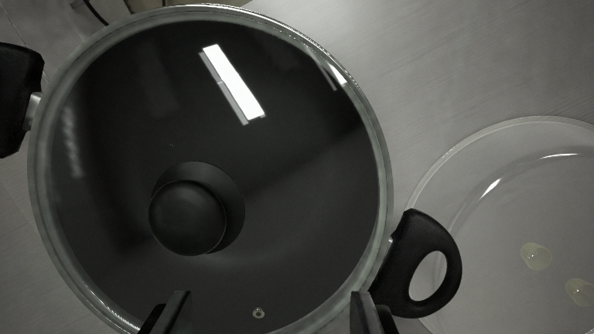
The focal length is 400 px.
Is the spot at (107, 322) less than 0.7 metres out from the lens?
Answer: Yep.
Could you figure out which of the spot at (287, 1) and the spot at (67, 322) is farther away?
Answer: spot at (67, 322)
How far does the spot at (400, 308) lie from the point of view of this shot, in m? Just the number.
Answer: 0.298
